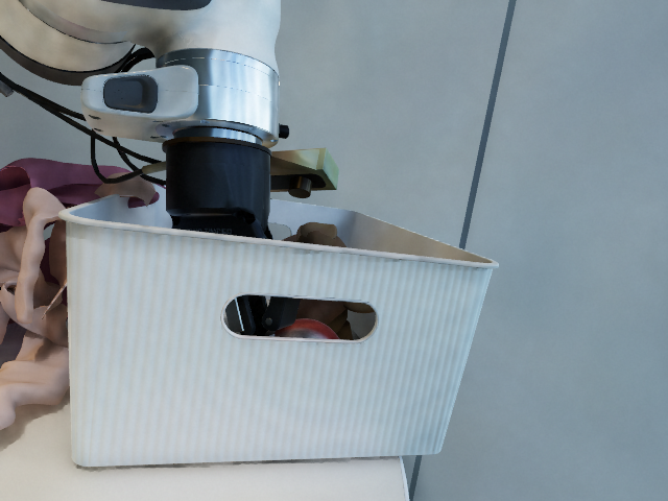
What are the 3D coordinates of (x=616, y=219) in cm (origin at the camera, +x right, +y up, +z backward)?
(45.2, 4.9, -67.2)

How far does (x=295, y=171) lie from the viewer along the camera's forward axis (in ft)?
1.179

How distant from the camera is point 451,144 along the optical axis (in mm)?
762

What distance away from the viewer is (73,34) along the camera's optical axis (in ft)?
0.861

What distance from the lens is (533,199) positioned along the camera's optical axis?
71.7cm

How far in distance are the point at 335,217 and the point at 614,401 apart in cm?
55.5

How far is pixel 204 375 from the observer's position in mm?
265

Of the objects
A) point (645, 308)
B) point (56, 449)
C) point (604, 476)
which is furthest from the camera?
point (604, 476)

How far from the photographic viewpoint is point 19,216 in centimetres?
38.6

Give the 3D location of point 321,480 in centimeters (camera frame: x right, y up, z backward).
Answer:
(-0.8, -15.7, -28.7)

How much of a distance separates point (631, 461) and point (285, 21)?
1032 millimetres

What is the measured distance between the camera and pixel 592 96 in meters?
0.669

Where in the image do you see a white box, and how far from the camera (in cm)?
(206, 388), 26.8 cm

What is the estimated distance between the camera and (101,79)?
0.829ft

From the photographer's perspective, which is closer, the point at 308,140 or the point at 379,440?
the point at 379,440

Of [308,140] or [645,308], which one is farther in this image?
[308,140]

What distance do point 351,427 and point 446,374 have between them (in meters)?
0.080

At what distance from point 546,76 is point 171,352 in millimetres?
716
